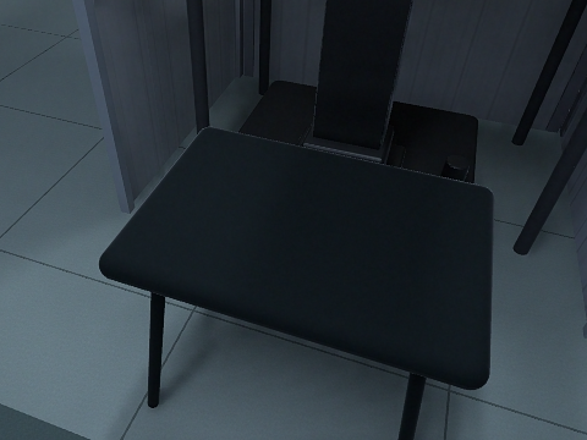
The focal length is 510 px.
How much distance separates the camera from the black seat seen at 232,199? Tell me briefly. It's 0.83 m away.
How much distance separates the camera from the spot at 239,75? Tell me briefly. It's 2.03 m away.
How much distance separates the camera from the spot at 14,138? Tell me briefly. It's 1.67 m away.
How much distance separates the camera from the spot at 417,135? Tell me briefly. It's 1.31 m away.
How much distance separates the camera from the spot at 176,320? Tell me briefly. It's 1.18 m away.
How much distance separates the camera from the spot at 186,290? Tell me briefly. It's 0.70 m away.
The black seat seen at 232,199 to the spot at 239,75, how far? Tell me briefly. They're about 1.33 m apart.
